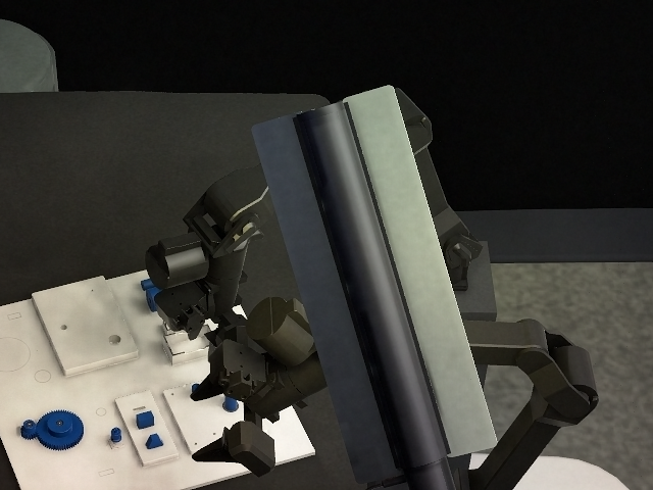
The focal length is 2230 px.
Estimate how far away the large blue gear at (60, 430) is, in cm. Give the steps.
Physical size ≈ 6.0 cm
Endpoints: (38, 430), (83, 430)
Size in the image = 83 − 38 = 45 px
Distance = focal length × physical size ÷ size in the image = 2230 × 6.0 ÷ 45 = 297.3 cm
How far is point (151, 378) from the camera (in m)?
3.015
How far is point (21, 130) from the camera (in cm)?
335.0
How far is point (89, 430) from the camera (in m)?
2.947
